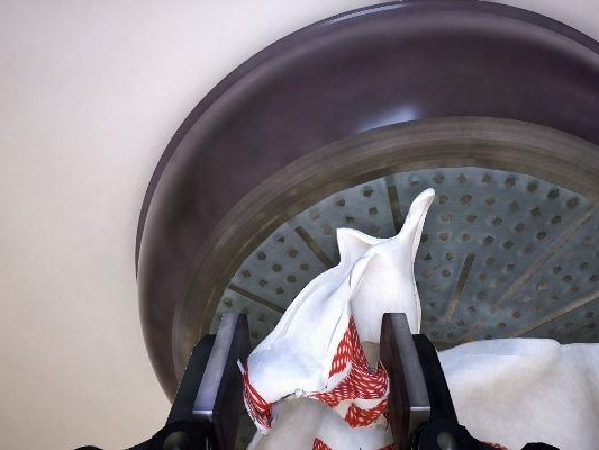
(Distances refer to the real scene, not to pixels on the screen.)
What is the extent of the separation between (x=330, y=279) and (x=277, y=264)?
31 mm

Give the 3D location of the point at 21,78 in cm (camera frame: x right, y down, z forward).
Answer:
(-12.8, -6.8, 19.2)

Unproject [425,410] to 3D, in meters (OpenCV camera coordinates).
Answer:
(0.029, 0.043, 0.092)

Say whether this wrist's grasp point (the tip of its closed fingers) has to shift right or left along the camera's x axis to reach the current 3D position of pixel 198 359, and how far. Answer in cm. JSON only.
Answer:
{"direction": "left", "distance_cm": 3.3}

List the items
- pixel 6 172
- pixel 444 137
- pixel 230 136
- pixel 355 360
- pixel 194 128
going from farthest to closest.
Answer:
1. pixel 6 172
2. pixel 194 128
3. pixel 230 136
4. pixel 444 137
5. pixel 355 360

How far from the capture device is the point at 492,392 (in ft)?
0.48

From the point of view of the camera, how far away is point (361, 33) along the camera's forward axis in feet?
0.51

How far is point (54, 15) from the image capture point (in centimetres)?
17.8

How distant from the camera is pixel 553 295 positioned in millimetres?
160

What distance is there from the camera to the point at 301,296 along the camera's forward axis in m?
0.13

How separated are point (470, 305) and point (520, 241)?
0.03 m

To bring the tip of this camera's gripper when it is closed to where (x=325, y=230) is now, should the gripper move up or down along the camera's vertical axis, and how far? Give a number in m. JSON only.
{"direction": "up", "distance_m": 0.031}

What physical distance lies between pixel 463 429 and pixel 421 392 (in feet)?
0.04

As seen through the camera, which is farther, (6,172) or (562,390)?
(6,172)

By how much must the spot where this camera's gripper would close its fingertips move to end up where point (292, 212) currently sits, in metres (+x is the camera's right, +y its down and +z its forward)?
(-0.008, -0.038, 0.018)

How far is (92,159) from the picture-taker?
0.21 metres

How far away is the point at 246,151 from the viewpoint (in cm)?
15.2

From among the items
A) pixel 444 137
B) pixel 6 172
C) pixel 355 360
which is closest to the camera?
pixel 355 360

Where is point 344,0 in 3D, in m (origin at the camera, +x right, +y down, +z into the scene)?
(0.019, -0.096, 0.171)

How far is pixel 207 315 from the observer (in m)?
0.17

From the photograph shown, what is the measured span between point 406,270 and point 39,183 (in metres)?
0.20

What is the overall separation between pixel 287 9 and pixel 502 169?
0.366ft

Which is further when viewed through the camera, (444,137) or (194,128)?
(194,128)

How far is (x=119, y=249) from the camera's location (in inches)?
9.30

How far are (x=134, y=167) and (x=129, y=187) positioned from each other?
0.01 meters

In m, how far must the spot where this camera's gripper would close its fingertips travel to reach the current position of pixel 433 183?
0.07

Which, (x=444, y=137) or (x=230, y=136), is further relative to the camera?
(x=230, y=136)
